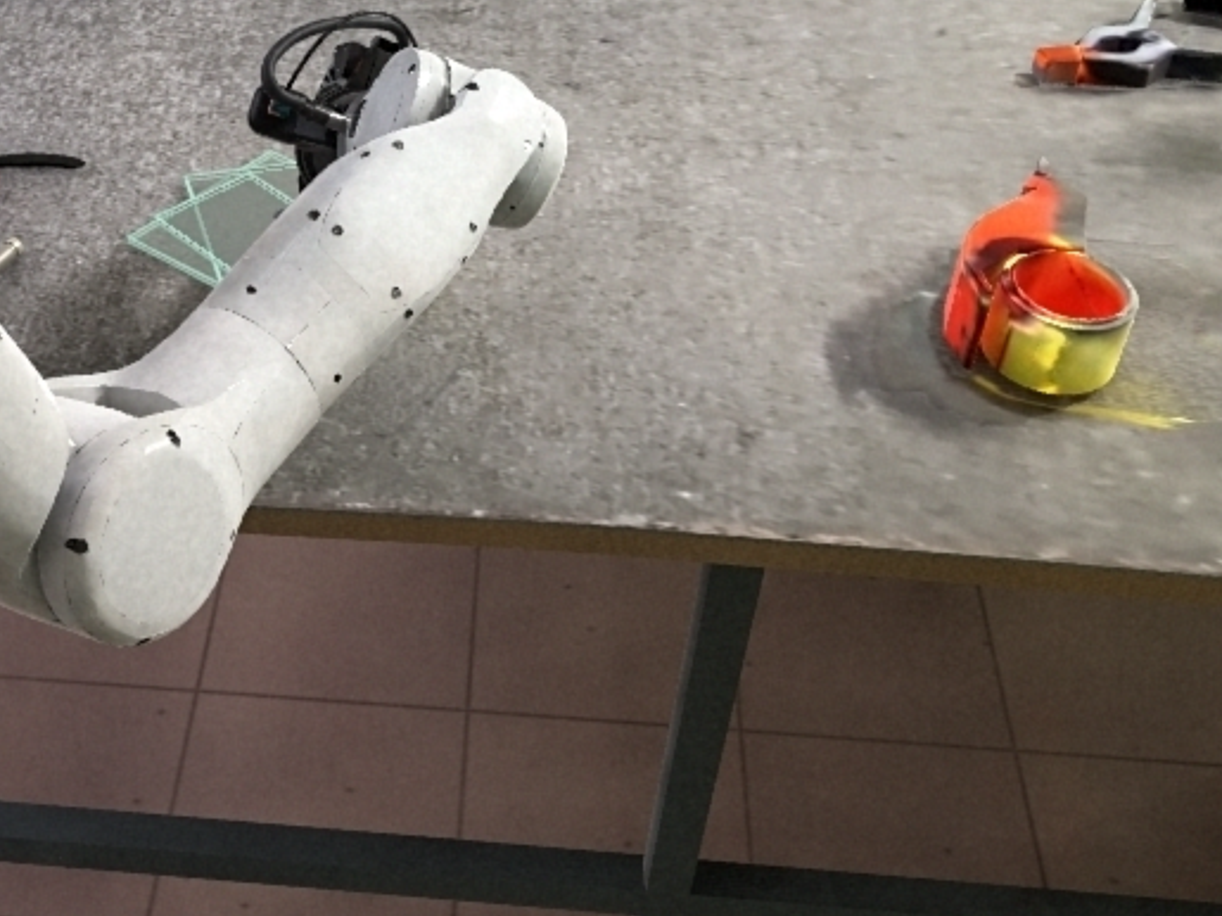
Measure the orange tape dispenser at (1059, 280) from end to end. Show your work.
Physical span ≈ 11.6 cm
Endpoints: (961, 249), (1138, 305)
Span in pixels = √((1138 - 961)² + (305 - 249)²) = 186 px
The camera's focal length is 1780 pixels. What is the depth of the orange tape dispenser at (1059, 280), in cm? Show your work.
Distance = focal length · physical span / span in pixels = 1780 · 11.6 / 186 = 111.0 cm
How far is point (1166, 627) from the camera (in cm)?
207.4
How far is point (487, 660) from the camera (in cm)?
199.7
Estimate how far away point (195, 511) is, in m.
0.783
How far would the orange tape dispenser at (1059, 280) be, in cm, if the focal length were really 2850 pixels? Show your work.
Distance = focal length · physical span / span in pixels = 2850 · 11.6 / 186 = 177.7 cm
